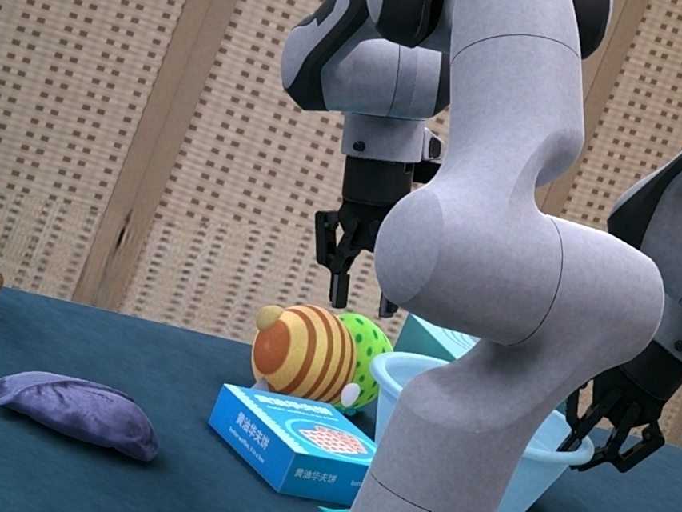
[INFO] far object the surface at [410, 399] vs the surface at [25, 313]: the surface at [25, 313]
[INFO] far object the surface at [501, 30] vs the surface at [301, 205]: the surface at [301, 205]
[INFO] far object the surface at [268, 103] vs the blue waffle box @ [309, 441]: the surface at [268, 103]
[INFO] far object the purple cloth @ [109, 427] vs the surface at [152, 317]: the surface at [152, 317]
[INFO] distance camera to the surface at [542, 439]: 2.7 m
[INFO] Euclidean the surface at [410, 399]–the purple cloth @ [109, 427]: 0.4 m
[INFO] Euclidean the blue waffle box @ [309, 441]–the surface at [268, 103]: 1.0 m
